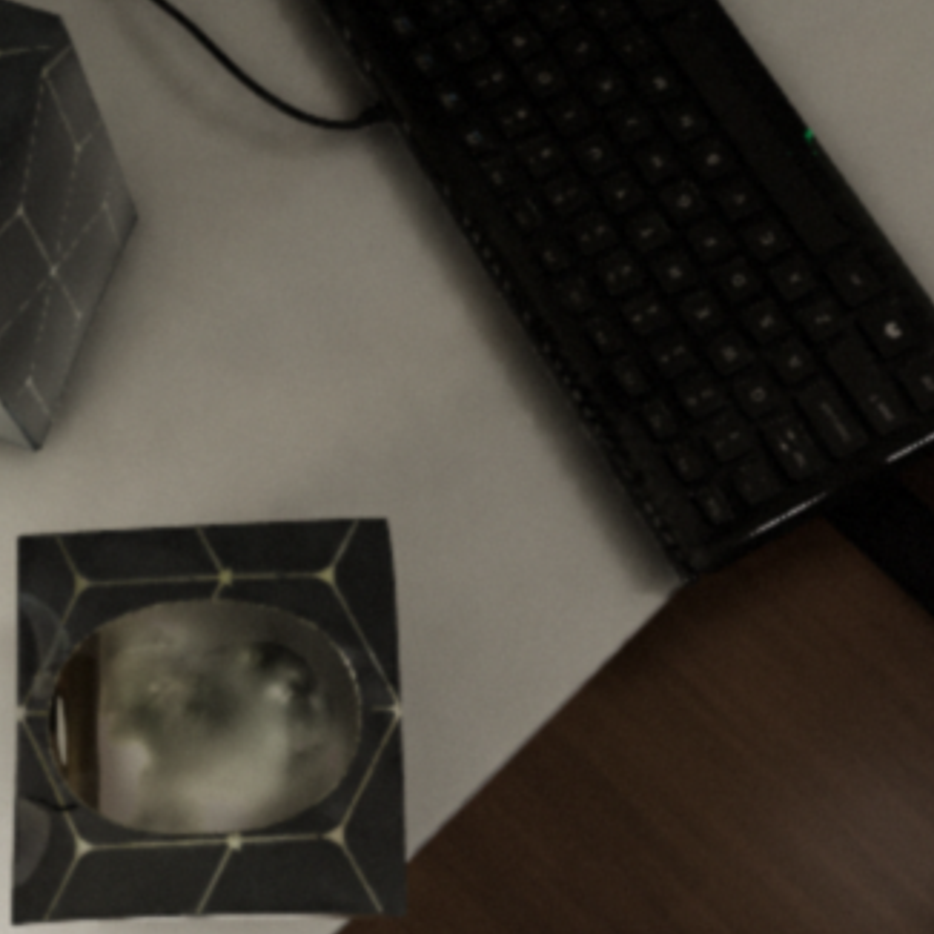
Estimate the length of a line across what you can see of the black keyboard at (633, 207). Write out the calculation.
Actual size ≈ 14.0 cm
Edge pixels: (502, 300), (787, 100)
Size in the image = √((787 - 502)² + (300 - 100)²) = 348 px
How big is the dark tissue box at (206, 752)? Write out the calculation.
Actual size ≈ 11.2 cm
Edge pixels: (203, 524), (209, 919)
Size in the image = √((209 - 203)² + (919 - 524)²) = 395 px
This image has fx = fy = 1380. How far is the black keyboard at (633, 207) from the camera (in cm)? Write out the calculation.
Depth = focal length × actual size / size in the image = 1380 × 14.0 / 348 = 55.5 cm
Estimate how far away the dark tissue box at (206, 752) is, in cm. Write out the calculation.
Depth = focal length × actual size / size in the image = 1380 × 11.2 / 395 = 39.1 cm
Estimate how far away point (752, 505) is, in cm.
49.7
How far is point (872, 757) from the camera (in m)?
1.230
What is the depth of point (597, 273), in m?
0.518
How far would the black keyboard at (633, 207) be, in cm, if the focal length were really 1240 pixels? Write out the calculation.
Depth = focal length × actual size / size in the image = 1240 × 14.0 / 348 = 49.9 cm
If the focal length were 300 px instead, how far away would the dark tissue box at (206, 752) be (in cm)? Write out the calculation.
Depth = focal length × actual size / size in the image = 300 × 11.2 / 395 = 8.5 cm
